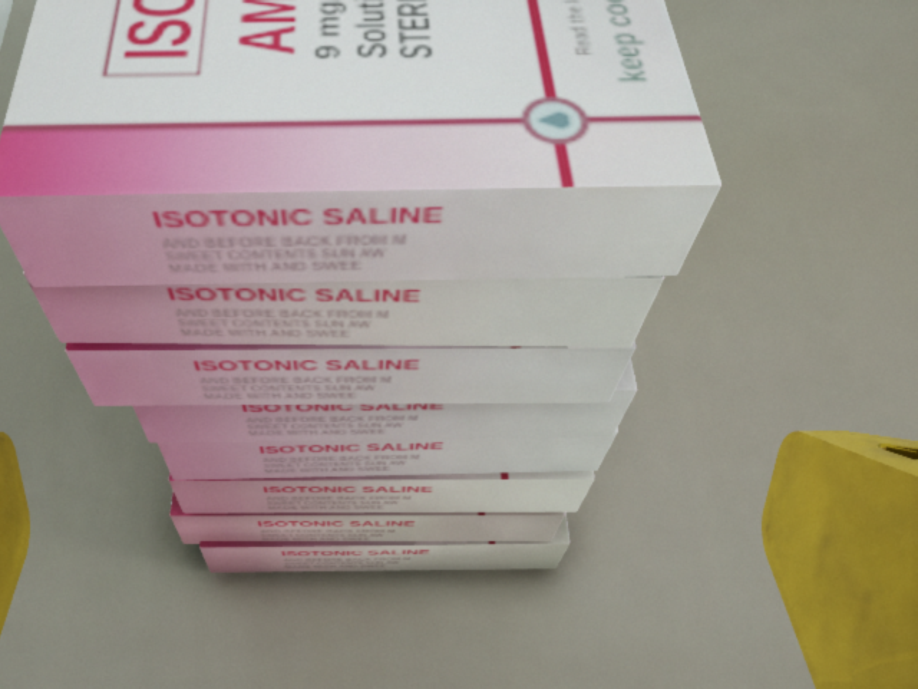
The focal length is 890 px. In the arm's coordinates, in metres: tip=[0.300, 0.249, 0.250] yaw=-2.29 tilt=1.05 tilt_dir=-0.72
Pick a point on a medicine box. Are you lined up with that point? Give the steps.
Medicine box: pixel (314, 559)
Spot straight below the gripper: below the image
Gap right in the image ≈ -0.017 m
Gap up in the image ≈ 0.054 m
Image right, in the arm's axes = (cos(yaw), sin(yaw)) = (cos(-2.29), sin(-2.29)) = (-0.659, -0.752)
Image up, in the arm's axes = (-sin(yaw), cos(yaw)) = (0.752, -0.659)
Move = gap right * image right + gap up * image up = -0.017 * (-0.659, -0.752) + 0.054 * (0.752, -0.659) = (0.052, -0.023) m
Target = tip + move = (0.300, 0.249) + (0.052, -0.023) = (0.352, 0.226) m
Length of the move = sqrt(0.052^2 + (-0.023)^2) = 0.057 m
Lined up (within 0.02 m)? 0.057 >= 0.02, so no
